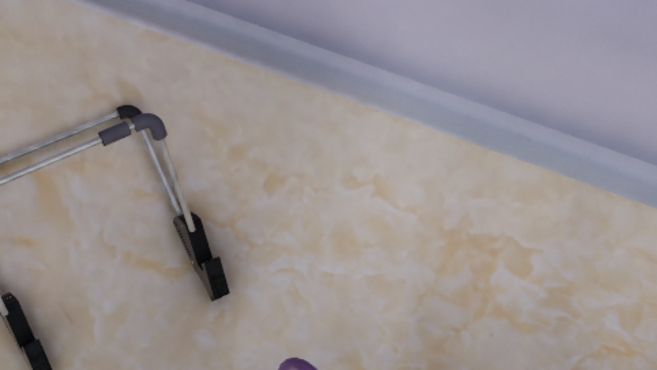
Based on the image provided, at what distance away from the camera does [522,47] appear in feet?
3.078

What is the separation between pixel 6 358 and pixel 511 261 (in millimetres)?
402

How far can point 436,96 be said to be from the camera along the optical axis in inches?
41.50

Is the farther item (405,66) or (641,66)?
(405,66)

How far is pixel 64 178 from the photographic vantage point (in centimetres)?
99.5

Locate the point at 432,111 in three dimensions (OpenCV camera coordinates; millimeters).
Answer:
(85, -60, 1050)

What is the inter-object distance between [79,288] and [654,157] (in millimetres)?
473

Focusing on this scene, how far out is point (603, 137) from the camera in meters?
1.042

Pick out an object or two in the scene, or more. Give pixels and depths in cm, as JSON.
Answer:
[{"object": "whiteboard stand", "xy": [216, 291], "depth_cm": 95.8}]

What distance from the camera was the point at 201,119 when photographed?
40.25 inches

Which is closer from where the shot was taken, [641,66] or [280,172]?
[641,66]

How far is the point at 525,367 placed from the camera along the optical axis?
1.001 m

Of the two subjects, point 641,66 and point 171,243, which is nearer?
point 641,66

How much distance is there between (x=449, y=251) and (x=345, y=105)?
0.476 ft

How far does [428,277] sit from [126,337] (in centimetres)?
24.2

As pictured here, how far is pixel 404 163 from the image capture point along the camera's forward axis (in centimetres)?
103.4

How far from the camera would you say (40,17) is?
1.029 meters

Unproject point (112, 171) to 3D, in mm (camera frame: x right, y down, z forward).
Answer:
(-170, -11, 1002)
